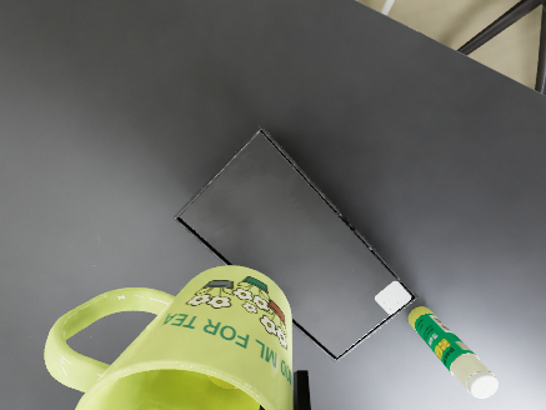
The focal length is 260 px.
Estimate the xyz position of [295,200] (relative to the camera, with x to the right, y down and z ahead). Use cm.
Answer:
(1.9, -0.1, 21.2)

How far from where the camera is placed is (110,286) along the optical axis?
307 millimetres

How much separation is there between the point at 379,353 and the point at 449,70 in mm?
327

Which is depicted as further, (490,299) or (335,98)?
(490,299)

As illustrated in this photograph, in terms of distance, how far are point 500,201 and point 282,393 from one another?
322 millimetres

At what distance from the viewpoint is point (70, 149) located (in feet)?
0.938

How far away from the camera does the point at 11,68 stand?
27.7 cm

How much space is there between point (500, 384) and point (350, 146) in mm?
391

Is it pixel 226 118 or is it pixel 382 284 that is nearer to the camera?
pixel 382 284

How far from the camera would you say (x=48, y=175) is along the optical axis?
11.42 inches

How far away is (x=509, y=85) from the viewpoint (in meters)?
0.267

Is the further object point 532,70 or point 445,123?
point 532,70

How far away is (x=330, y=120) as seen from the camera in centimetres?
27.6

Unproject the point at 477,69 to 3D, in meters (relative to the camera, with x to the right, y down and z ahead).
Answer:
(0.202, -0.129, 0.265)

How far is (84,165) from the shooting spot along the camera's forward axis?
0.288 meters

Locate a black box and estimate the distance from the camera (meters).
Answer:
(265, 208), 0.213 meters

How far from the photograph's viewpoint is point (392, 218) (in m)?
0.288

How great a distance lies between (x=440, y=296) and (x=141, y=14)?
0.426 meters
